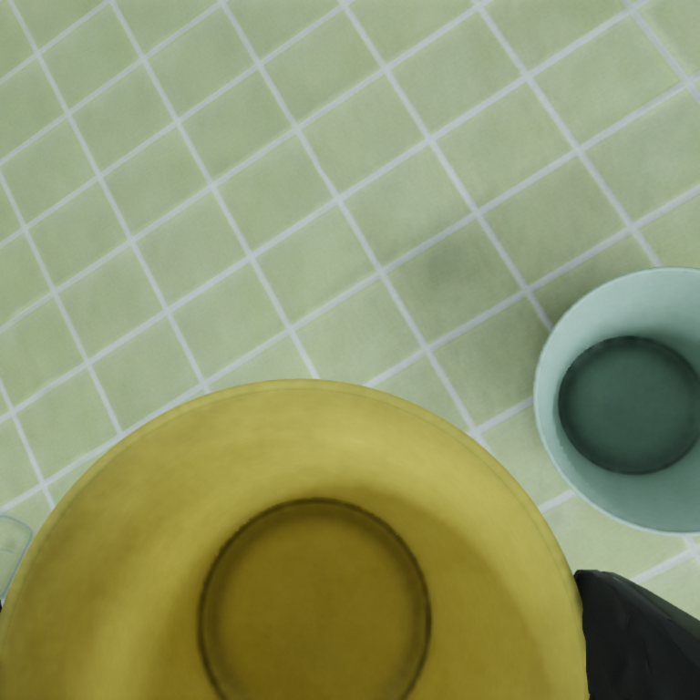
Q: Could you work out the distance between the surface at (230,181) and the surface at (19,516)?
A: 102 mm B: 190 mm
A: B
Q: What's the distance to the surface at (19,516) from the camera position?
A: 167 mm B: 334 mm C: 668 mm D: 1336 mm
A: B
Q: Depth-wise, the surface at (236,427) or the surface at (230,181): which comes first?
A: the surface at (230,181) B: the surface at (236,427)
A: B
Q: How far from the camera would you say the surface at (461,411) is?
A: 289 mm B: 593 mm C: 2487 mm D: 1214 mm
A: A
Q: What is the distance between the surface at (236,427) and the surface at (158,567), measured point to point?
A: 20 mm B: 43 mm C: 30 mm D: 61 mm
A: B
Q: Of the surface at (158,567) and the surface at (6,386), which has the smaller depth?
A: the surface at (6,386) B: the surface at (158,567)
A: B
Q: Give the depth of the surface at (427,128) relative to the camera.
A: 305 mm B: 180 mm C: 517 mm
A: A
